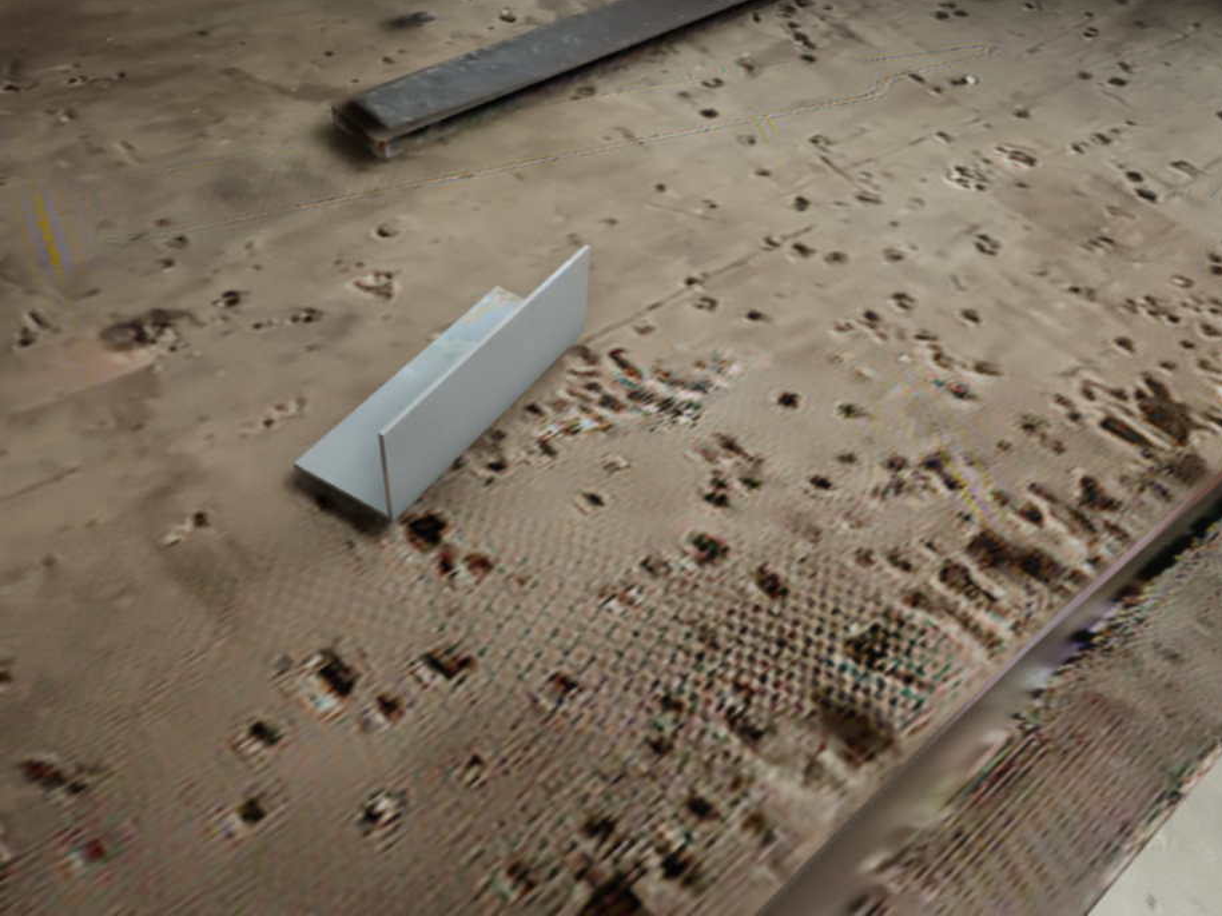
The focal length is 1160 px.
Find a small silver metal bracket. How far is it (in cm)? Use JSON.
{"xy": [456, 373], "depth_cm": 15.3}
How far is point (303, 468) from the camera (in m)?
0.16
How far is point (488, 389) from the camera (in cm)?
16.3
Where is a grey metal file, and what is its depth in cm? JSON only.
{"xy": [604, 40], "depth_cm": 24.6}
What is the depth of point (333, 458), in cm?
16.1
